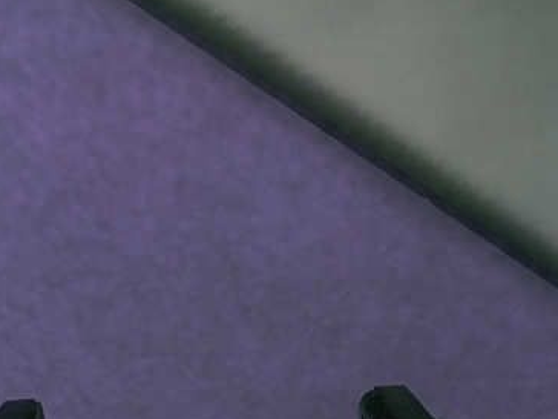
(1) Tell me the distance between the camera and the spot at (x=382, y=307). (Unit: centimeters) Return JSON.
Solution: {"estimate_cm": 17.7}
(2) Give me the depth of the spot at (x=278, y=88). (Unit: centimeters) Return JSON.
Solution: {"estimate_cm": 16.2}
(3) How far back from the lens is the spot at (x=227, y=379) (centimeters)? Return JSON.
Solution: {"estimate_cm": 18.9}
(4) How much distance separates the camera from the spot at (x=494, y=131) (centimeters)? Return JSON.
Solution: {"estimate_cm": 16.4}
(5) how far between the spot at (x=494, y=131) and the spot at (x=278, y=88)
(Unit: centimeters) Return JSON.
Solution: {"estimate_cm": 3.6}
(6) please estimate depth for the spot at (x=193, y=183)
(Unit: centimeters) Return JSON.
Solution: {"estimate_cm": 17.1}
(7) Say the depth of the spot at (x=485, y=370). (Unit: centimeters) Return JSON.
Solution: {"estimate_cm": 18.0}
(8) How far does the spot at (x=512, y=209) lie from the point of view of this shot (centimeters)? Return JSON.
Solution: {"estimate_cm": 17.0}
